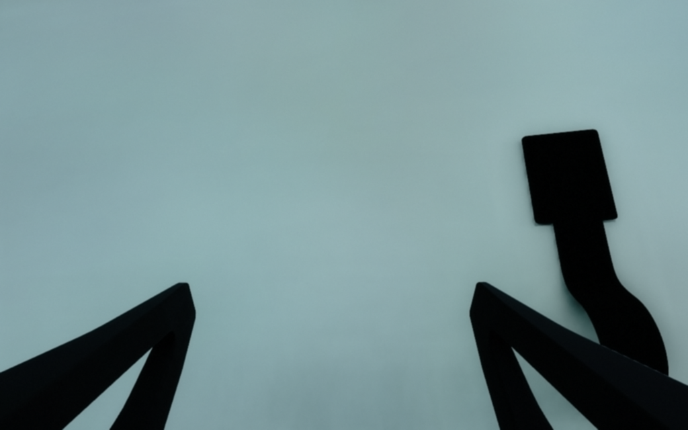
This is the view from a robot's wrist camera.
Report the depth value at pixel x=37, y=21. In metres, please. Roughly 0.305 m from the viewpoint.
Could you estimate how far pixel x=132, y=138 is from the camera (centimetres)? It's about 24.1 cm away.
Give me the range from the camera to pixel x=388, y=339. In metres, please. Looks like 0.168 m.
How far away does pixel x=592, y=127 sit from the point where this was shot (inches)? I'd say 7.0 in.
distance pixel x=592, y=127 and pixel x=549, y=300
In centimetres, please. I'd say 8.7 cm.
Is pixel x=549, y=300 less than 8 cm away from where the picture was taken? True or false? false
